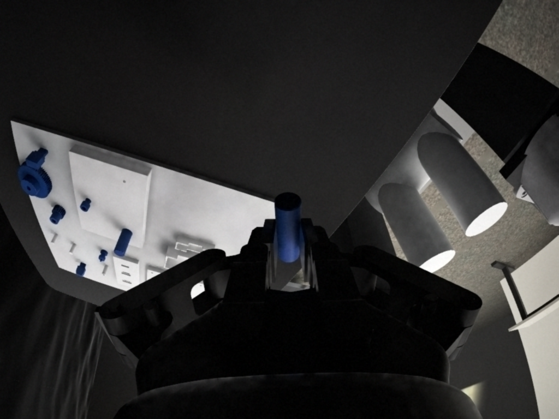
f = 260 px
How far into the scene is pixel <422, 1>, counting from the camera?
About 14.8 centimeters.
quick q: the blue peg at <117, 250> under 70 centimeters from the cam?
Yes
At what distance from the camera does pixel <266, 129> appear?
24.5 centimeters, roughly.
Estimate how far the blue peg at <117, 250> lies from the blue round gear at <40, 181> in the physical scene.
About 15.2 centimeters.
What's the z-distance of pixel <220, 156> from the camera?
Roughly 26.7 centimeters.
What is the distance between the camera and the blue round gear at <40, 181>?
About 25.3 centimeters.
What's the depth of pixel <293, 319> in this frame?
About 7.1 centimeters from the camera.
